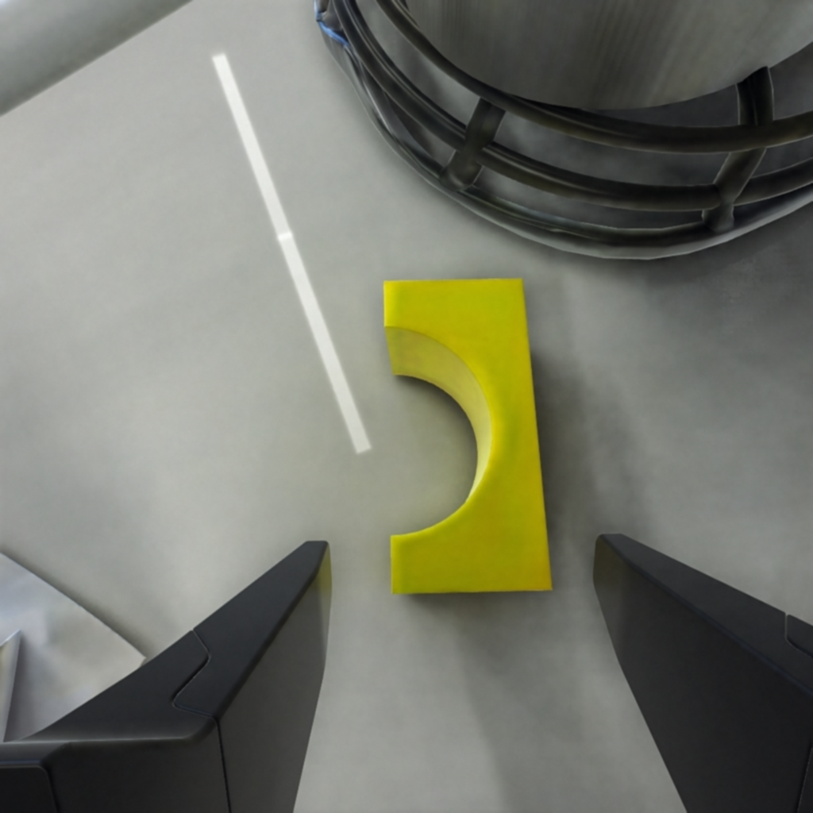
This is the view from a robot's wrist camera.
Prompt: What is the depth gap between the gripper fingertips and the black paper towel holder located at <774, 190>, along the approach direction only? A rough figure will do.
Response: 5cm

Prompt: how far left right up down to get on the black paper towel holder located at <774, 190>
A rough figure will do.
Response: 7cm right, 7cm up

Prompt: If we only count the gripper's forward direction, how far is the point at <407, 63> from the fingertips? A rough figure will do.
Response: 10cm

Prompt: how much to nudge the hand left or right for the point at <789, 156>
A rough figure will do.
Response: 10cm right

Prompt: How far left/right, up/down and in/out from the fingertips is the point at <615, 340>? A rough figure will do.
Response: 4cm right, 3cm up, 6cm forward

